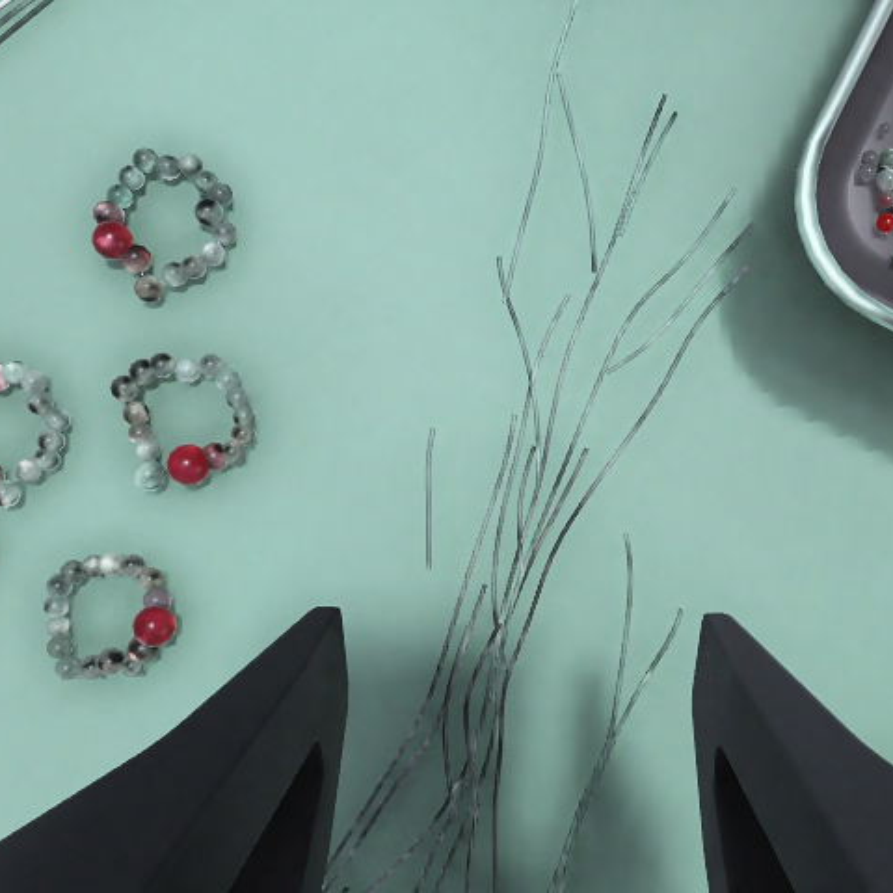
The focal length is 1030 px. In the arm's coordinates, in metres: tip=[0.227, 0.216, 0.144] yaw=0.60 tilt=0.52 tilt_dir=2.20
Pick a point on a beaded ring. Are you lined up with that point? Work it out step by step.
Beaded ring: at (108, 235)
Going straight down, the gripper lands at: (531, 553)
Offset right in the image ≈ -0.082 m
Offset up in the image ≈ 0.060 m
Image right, in the arm's axes = (cos(yaw), sin(yaw)) = (cos(0.60), sin(0.60)) = (0.825, 0.565)
Image up, in the arm's axes = (-sin(yaw), cos(yaw)) = (-0.565, 0.825)
Move = offset right · image right + offset up · image up = -0.082 · (0.825, 0.565) + 0.060 · (-0.565, 0.825) = (-0.102, 0.003) m
Target = tip + move = (0.227, 0.216) + (-0.102, 0.003) = (0.125, 0.219) m
Distance to move = √((-0.102)² + 0.003²) = 0.102 m
Lined up (within 0.02 m)? 0.102 ≥ 0.02, so no
